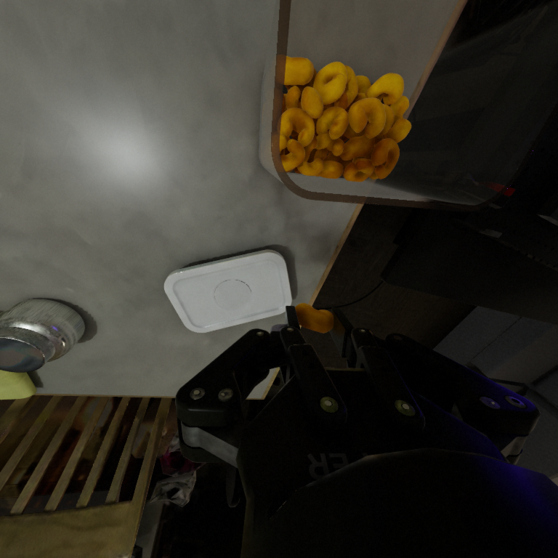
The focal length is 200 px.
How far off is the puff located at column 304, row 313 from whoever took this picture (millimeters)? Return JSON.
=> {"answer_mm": 157}
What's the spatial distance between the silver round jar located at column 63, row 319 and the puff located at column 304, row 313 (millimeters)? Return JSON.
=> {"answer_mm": 320}
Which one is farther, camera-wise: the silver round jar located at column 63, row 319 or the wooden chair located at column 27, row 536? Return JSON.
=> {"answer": "wooden chair"}
